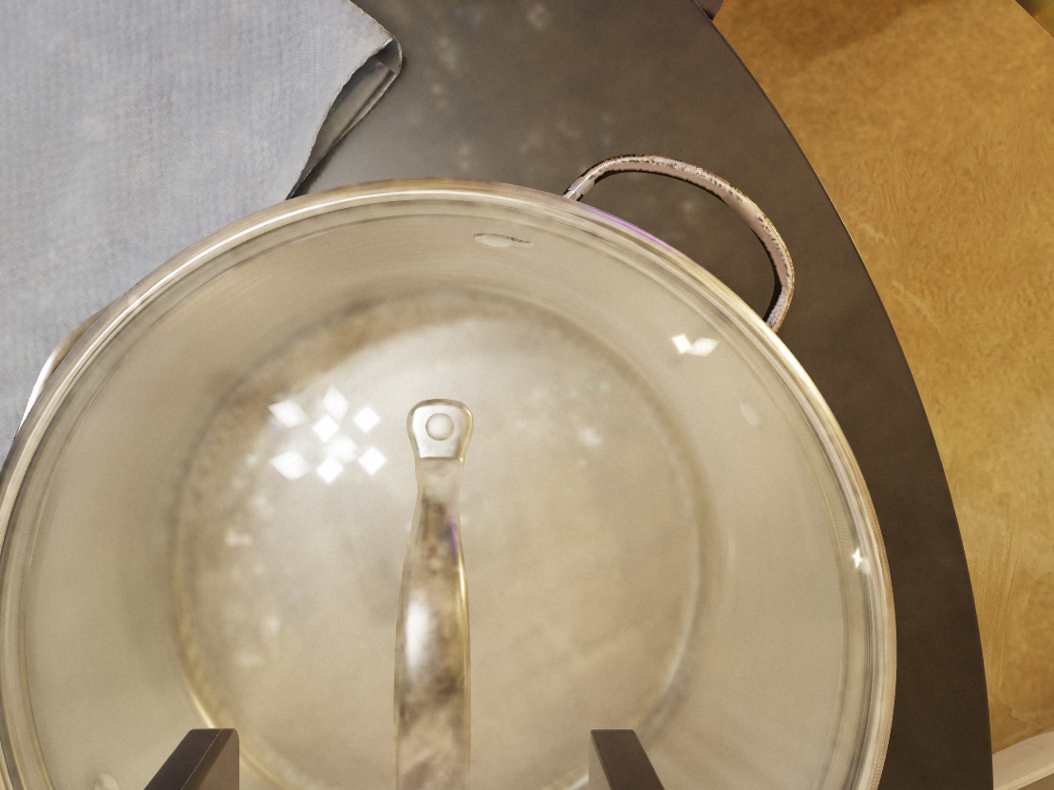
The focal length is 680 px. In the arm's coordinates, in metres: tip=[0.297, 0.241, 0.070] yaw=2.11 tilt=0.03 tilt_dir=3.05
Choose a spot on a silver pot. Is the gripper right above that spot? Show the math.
Silver pot: at (670, 165)
Where the gripper would land: (417, 736)
Error right in the image ~ 0.074 m
Error up in the image ~ 0.136 m
Image right, in the arm's axes = (cos(yaw), sin(yaw)) = (cos(2.11), sin(2.11)) = (-0.513, 0.858)
Image up, in the arm's axes = (-sin(yaw), cos(yaw)) = (-0.858, -0.513)
Move = error right * image right + error up * image up = 0.074 * (-0.513, 0.858) + 0.136 * (-0.858, -0.513) = (-0.155, -0.006) m
Goal = tip + move = (0.297, 0.241) + (-0.155, -0.006) = (0.142, 0.235) m
Length of the move = sqrt((-0.155)**2 + (-0.006)**2) = 0.155 m
Lined up (within 0.02 m)? 0.155 >= 0.02, so no
